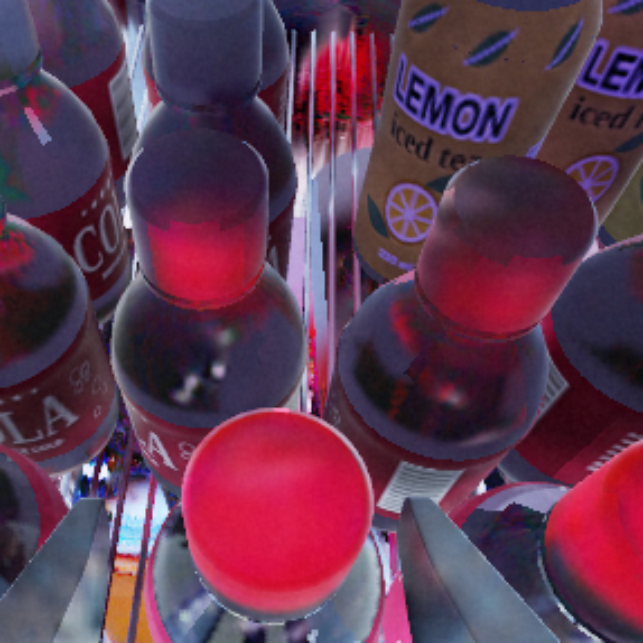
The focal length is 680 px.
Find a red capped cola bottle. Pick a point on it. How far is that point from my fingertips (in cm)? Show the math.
Where the fingertips would meet: pixel (253, 518), depth ≈ 11.2 cm
Red capped cola bottle: pixel (287, 632), depth ≈ 11.6 cm
Ahead = object depth - fingertip depth = 11.6 - 11.2 = 0.4 cm
Right of the fingertips ≈ 0.6 cm
Down from the fingertips ≈ 2.1 cm
Straight-line distance = √(ahead² + right² + down²) = √(0.4² + 0.6² + 2.1²) = 2.2 cm
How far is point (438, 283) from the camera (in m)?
0.13
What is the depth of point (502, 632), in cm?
8.3
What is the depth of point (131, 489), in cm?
35.8
